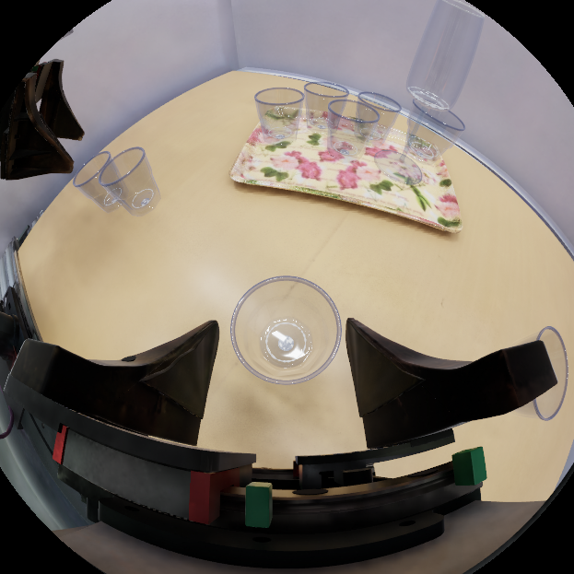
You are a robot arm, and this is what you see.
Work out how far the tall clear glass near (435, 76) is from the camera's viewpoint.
4.9 inches

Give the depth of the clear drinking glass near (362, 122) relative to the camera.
7.9 inches

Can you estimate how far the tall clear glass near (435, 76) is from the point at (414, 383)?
10.3 inches

